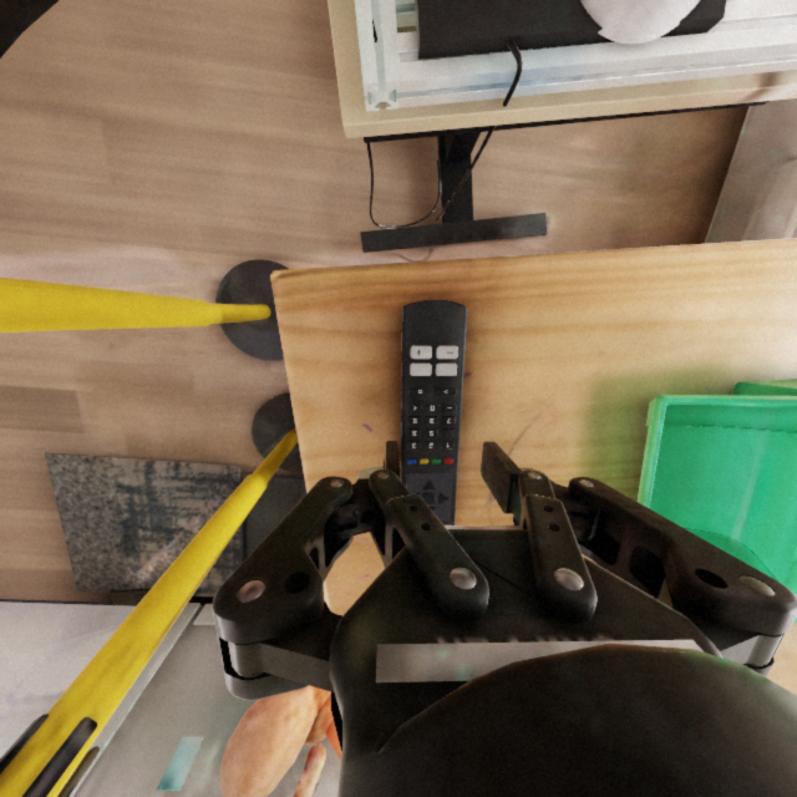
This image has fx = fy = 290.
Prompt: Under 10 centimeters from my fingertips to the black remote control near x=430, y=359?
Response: yes

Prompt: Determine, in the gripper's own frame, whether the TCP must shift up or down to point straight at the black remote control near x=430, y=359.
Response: up

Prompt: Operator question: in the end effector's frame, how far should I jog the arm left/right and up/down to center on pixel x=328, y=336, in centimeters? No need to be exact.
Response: left: 7 centimeters and up: 7 centimeters

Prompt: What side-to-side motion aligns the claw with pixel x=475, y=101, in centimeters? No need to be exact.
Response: right: 7 centimeters

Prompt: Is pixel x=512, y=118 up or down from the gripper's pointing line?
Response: up

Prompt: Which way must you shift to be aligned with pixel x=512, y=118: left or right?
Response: right

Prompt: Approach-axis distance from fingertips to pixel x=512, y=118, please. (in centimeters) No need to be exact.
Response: 25 centimeters

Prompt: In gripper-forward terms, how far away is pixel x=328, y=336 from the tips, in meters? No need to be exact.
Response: 0.03 meters

